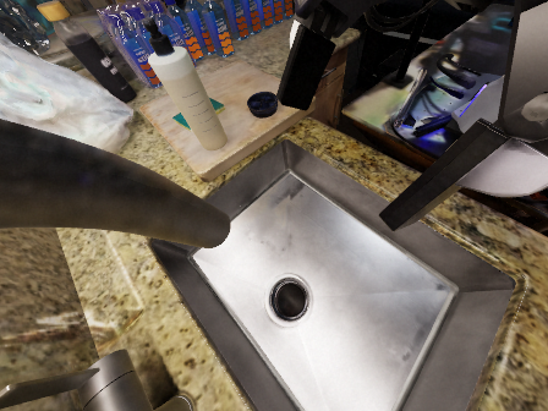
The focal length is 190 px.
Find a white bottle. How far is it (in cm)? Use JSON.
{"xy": [187, 91], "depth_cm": 31.5}
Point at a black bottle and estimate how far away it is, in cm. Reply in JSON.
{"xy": [116, 86], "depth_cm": 58.7}
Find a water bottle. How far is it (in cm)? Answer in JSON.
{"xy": [217, 37], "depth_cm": 68.9}
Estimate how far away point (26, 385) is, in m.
0.15
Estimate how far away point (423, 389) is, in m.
0.31
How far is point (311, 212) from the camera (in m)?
0.54
